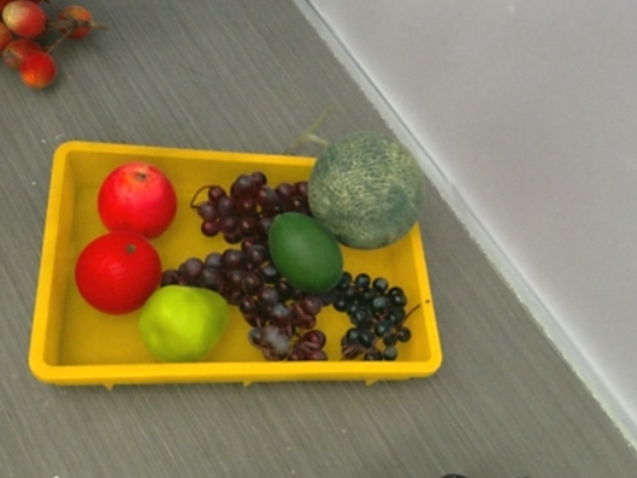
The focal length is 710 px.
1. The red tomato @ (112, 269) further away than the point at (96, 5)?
no
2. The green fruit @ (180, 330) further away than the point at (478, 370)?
no
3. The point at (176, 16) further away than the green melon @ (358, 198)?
yes
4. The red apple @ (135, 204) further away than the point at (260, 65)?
no
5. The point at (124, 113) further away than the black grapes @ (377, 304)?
yes
